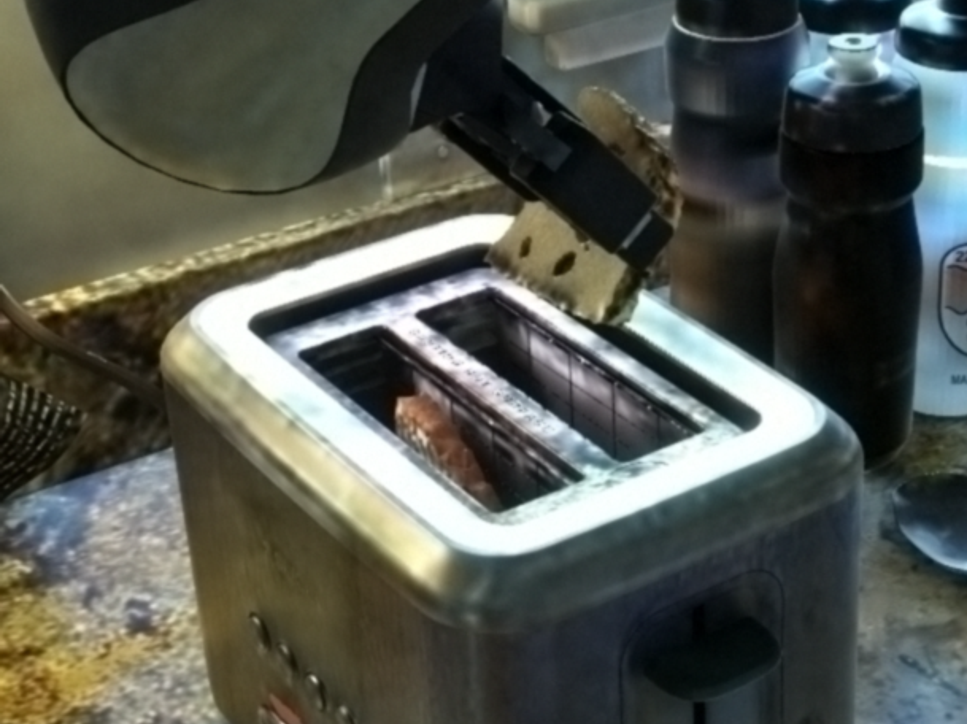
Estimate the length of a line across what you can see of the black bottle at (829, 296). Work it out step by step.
Real size ≈ 7.3 cm
Opposite edges: (773, 296), (920, 298)
Size in pixels = sqrt((920 - 773)^2 + (298 - 296)^2) = 147 px
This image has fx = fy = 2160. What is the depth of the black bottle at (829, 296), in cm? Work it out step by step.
Distance = focal length * real size / size in pixels = 2160 * 7.3 / 147 = 107.3 cm
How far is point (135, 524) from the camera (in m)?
1.091
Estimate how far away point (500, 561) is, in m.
0.704
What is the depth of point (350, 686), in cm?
78.8
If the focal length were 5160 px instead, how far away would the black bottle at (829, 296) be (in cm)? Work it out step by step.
Distance = focal length * real size / size in pixels = 5160 * 7.3 / 147 = 256.2 cm
